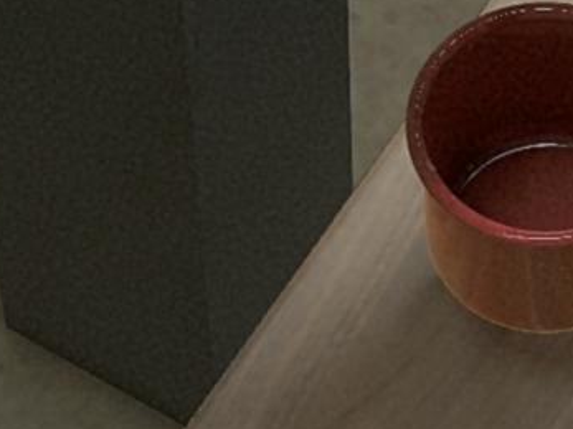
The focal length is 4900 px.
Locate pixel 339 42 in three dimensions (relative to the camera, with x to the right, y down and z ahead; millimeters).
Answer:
(27, -88, 2499)

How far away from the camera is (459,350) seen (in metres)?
1.73

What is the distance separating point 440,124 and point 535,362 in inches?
4.30

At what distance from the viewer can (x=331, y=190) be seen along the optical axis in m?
2.62

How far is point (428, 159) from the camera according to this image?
161.8 centimetres

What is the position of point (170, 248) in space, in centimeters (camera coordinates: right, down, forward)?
(-5.9, 1.7, 248.3)

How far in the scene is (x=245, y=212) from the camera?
8.186ft

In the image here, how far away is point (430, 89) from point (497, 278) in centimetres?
6.7

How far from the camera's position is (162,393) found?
265.5 cm

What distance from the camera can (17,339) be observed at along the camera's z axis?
8.878 ft

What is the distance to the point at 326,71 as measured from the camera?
8.213 ft

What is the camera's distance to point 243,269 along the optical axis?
2544 millimetres

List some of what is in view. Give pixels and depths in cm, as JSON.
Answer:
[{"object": "red cup", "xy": [509, 210], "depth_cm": 169.5}]
